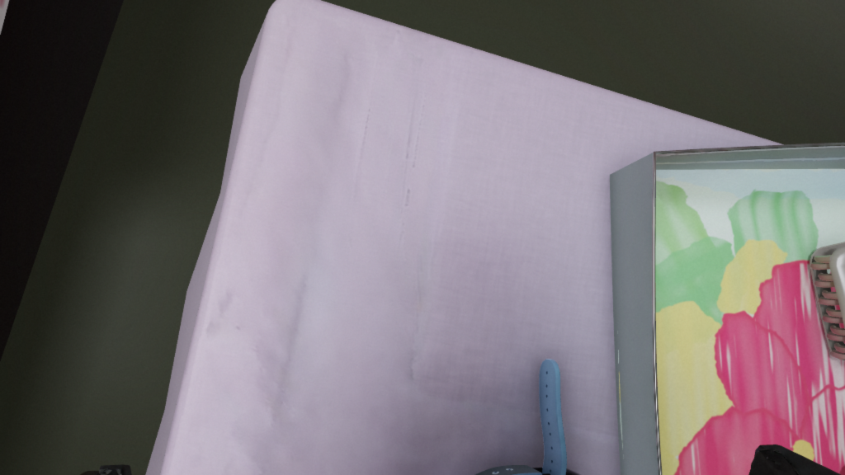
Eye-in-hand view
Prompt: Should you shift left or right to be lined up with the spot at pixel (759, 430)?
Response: Right.

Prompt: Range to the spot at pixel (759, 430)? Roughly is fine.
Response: 17in.

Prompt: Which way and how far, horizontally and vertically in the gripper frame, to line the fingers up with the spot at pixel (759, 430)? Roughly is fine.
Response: Right by 7in; down by 8in.

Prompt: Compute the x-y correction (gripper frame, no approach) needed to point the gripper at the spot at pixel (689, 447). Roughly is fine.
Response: Right by 5in; down by 8in.

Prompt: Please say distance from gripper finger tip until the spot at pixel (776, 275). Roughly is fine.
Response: 15in.

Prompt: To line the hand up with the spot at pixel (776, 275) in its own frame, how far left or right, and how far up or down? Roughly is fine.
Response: Right by 8in; down by 6in.

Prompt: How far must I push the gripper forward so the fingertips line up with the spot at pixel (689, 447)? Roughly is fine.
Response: 10in.

